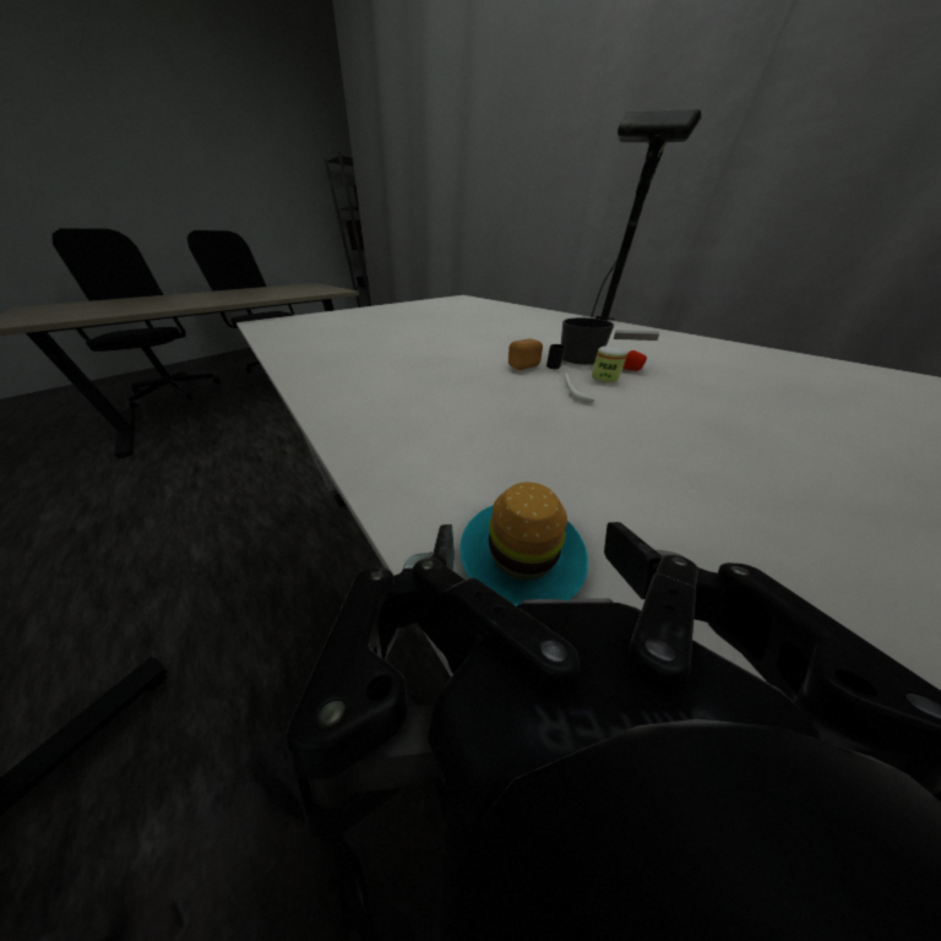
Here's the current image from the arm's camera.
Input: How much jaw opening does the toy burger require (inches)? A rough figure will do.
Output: 2
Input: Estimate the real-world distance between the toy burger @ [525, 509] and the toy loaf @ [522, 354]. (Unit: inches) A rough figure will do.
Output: 16
